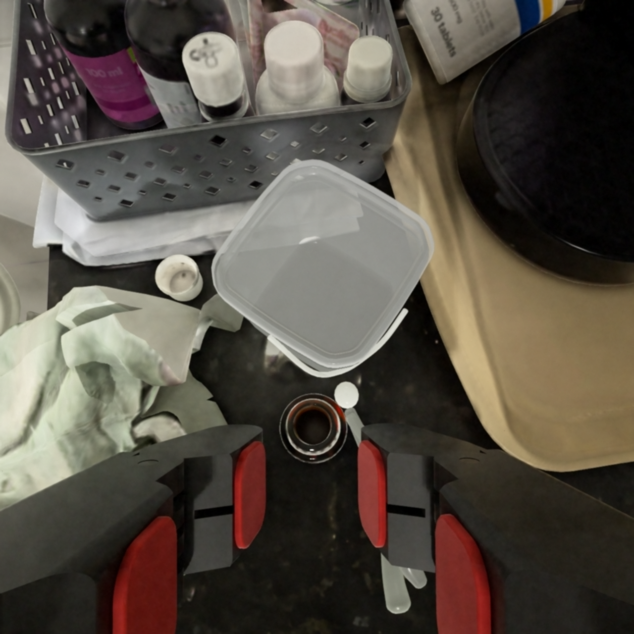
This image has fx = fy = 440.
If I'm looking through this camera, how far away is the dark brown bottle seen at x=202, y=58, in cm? Roughly 19.3 cm from the viewpoint.
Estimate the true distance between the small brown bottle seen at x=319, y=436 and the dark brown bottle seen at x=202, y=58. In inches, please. ~7.6 in
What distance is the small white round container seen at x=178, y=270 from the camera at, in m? I'd say 0.271 m.
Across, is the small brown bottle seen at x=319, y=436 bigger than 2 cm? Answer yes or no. Yes.
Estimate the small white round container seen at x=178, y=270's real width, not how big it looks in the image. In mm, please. Somewhere near 28 mm.
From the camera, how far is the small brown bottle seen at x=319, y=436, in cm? Somewhere near 24.2 cm.
